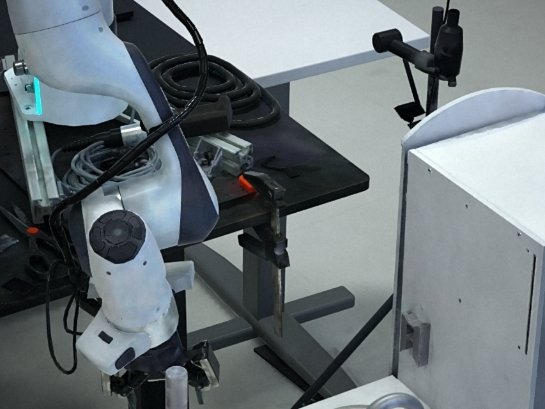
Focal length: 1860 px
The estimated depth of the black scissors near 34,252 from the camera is 2.52 m.
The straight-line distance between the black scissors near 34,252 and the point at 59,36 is 0.41 m.
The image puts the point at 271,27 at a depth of 3.31 m.
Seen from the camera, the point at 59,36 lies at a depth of 2.21 m.
